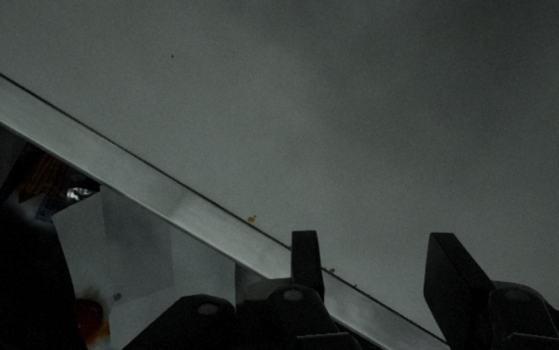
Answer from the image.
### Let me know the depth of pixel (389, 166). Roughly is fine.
roughly 23 cm

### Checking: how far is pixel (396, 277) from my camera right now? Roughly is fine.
roughly 24 cm

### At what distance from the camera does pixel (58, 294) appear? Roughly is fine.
roughly 56 cm

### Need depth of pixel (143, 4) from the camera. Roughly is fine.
roughly 21 cm

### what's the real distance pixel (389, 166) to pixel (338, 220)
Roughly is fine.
roughly 3 cm

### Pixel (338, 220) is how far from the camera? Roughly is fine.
roughly 24 cm

